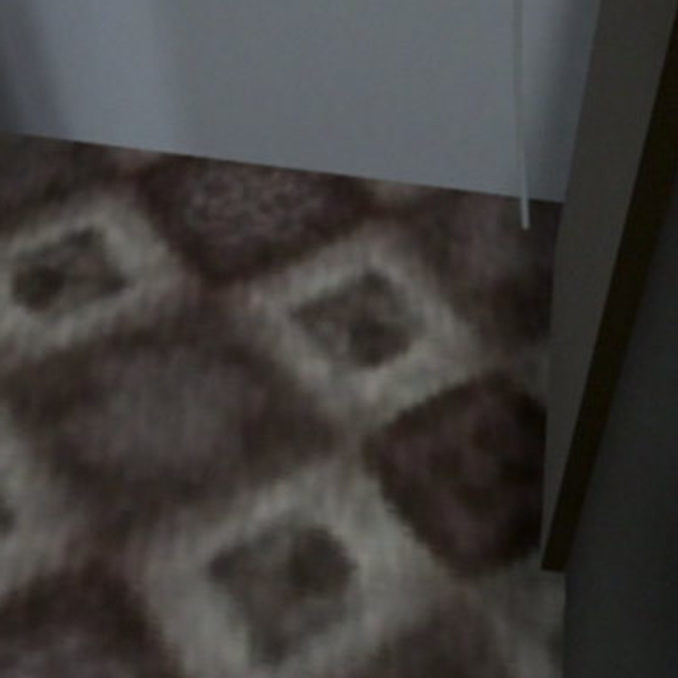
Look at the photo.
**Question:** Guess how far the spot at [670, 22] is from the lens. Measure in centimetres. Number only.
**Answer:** 45.0

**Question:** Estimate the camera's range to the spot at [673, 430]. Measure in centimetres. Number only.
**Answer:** 45.8

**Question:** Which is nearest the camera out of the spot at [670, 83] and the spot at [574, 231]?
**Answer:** spot at [670, 83]

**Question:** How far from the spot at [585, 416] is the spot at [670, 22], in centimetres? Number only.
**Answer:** 28.4

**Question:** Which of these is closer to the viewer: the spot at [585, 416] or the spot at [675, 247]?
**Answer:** spot at [675, 247]

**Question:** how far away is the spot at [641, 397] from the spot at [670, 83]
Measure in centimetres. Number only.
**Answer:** 16.5

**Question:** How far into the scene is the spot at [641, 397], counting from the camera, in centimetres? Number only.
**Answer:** 54.8

